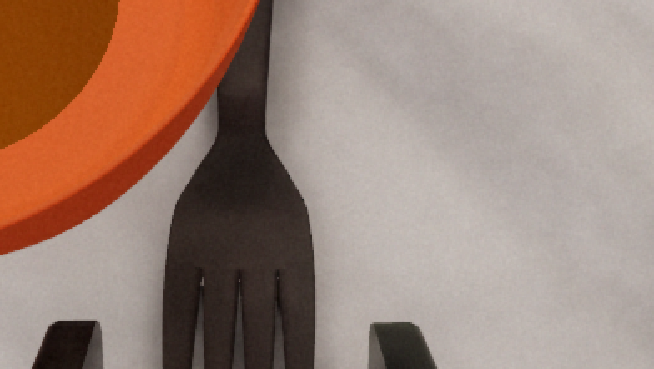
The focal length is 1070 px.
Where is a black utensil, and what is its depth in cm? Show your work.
Pixel: (246, 221)
Edges: (171, 217), (308, 217)
Apparent size = 308 - 171 = 137 px
Actual size ≈ 2.3 cm
Depth = focal length · actual size / apparent size = 1070 · 2.3 / 137 = 18.0 cm
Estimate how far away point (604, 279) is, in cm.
17.6
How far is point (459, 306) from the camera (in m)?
0.181
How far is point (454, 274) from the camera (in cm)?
18.3
